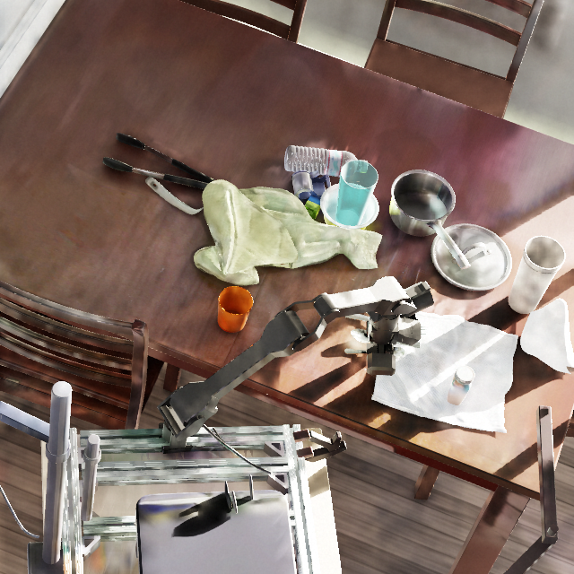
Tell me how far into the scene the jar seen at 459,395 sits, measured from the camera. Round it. 3.6 meters
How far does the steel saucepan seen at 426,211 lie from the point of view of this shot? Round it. 4.0 meters
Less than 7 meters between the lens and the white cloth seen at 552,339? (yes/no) yes
